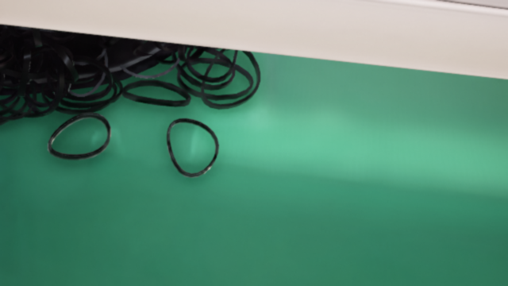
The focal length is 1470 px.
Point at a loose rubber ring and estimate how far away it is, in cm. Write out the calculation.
Position in the image: (86, 156)
Edges: (49, 152), (109, 125)
Apparent size = sqrt((109 - 49)**2 + (152 - 125)**2) = 66 px
Physical size ~ 3.2 cm
Depth = focal length * physical size / apparent size = 1470 * 3.2 / 66 = 71.3 cm
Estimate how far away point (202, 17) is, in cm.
28.1
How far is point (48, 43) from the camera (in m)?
0.678
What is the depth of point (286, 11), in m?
0.277
